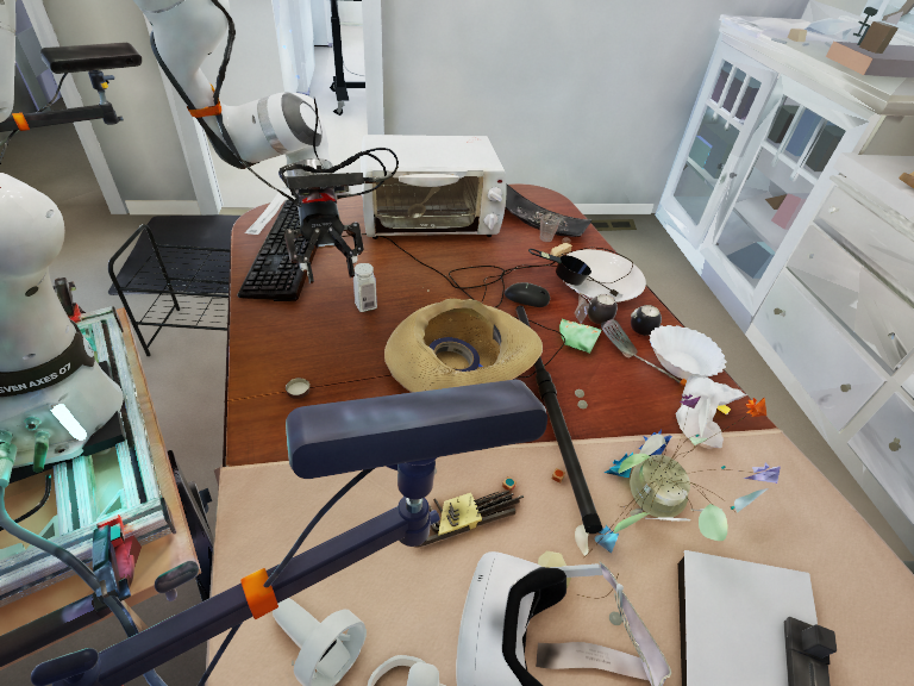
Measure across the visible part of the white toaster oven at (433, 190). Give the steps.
Physical size: about 27.8 cm
Opposite edges: (432, 135), (434, 234)
Apparent size = sqrt((434 - 432)^2 + (234 - 135)^2) = 99 px
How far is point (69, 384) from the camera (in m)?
0.71
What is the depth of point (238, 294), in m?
1.19
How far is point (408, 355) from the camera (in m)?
0.97
